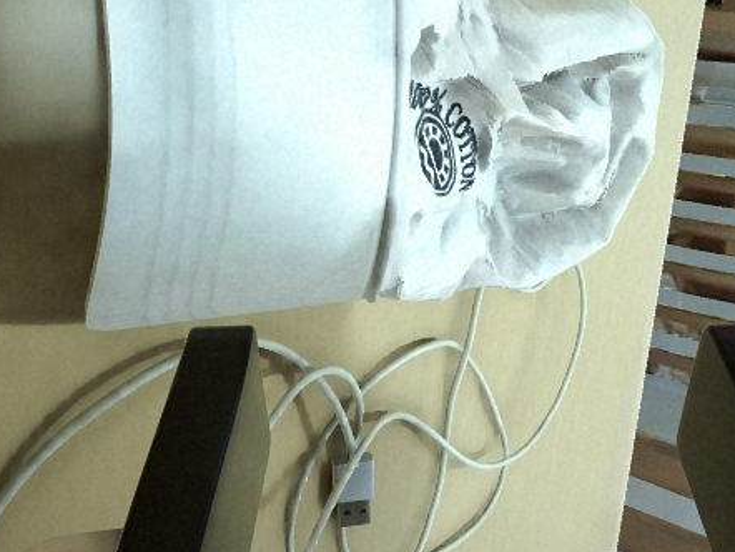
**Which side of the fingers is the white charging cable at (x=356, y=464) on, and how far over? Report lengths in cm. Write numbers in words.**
Three centimetres left

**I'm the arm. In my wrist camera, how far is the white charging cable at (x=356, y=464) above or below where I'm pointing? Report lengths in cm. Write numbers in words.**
Seventeen centimetres down

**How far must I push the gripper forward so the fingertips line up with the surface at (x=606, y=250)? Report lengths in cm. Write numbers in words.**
Thirty-three centimetres

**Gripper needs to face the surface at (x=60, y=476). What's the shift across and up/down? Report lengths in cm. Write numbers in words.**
Ten centimetres left, ten centimetres down

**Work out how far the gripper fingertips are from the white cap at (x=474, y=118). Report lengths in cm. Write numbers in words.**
Sixteen centimetres

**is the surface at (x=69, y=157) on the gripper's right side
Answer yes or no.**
No

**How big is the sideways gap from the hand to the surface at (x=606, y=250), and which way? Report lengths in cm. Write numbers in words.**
Twelve centimetres right

